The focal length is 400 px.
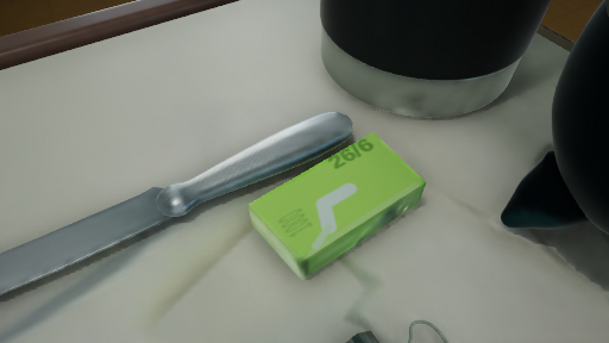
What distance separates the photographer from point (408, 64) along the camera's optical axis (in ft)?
0.621

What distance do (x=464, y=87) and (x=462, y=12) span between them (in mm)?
44

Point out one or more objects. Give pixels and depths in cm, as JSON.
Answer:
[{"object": "green box", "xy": [378, 194], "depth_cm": 16.3}, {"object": "silver table knife", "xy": [203, 187], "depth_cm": 17.4}]

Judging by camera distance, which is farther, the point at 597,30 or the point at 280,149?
the point at 280,149

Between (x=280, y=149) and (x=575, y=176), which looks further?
(x=280, y=149)

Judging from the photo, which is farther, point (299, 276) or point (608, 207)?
point (299, 276)

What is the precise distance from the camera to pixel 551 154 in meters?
0.151

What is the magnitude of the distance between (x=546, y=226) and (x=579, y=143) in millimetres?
46

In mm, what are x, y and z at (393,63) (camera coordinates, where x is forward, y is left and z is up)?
(192, -43, 52)

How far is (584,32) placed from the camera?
12.4cm

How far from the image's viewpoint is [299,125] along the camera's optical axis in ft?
0.641

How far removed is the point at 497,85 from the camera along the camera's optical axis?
0.209 meters

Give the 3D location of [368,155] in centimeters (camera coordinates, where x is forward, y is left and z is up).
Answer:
(17.6, -2.8, 0.7)

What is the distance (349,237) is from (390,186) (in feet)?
0.093

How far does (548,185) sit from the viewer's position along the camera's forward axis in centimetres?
14.5

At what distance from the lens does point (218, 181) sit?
0.176 meters

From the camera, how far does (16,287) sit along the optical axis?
0.152 meters

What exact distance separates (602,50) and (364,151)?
0.091 m
